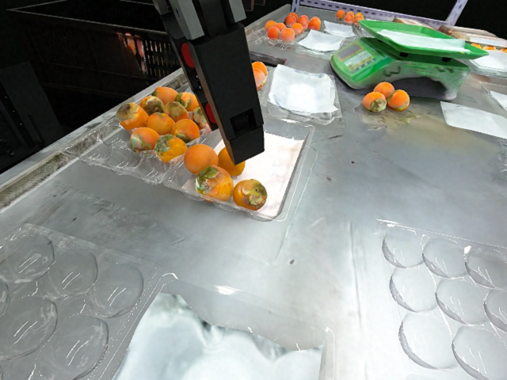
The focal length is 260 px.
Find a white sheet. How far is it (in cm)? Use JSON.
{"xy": [316, 99], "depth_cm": 57.5}
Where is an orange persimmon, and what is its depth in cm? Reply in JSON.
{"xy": [173, 144], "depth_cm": 34.8}
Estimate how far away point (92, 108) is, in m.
0.99
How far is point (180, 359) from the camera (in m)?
0.19
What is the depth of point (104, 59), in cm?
85.1
